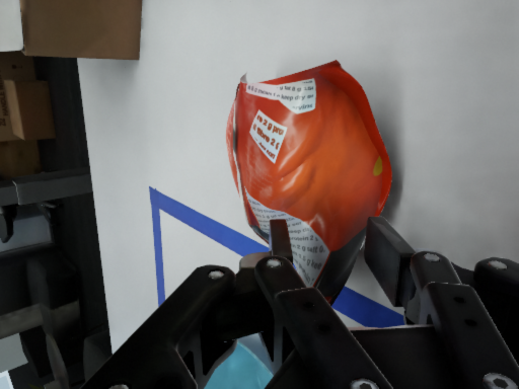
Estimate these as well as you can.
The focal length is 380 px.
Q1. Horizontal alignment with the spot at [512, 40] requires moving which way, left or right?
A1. right

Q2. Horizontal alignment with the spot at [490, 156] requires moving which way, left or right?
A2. right

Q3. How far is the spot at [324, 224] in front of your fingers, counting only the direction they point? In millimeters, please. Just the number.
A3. 31

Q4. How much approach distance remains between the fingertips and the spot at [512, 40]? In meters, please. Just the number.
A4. 0.031

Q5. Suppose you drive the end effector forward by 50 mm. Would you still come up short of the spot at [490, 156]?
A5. No

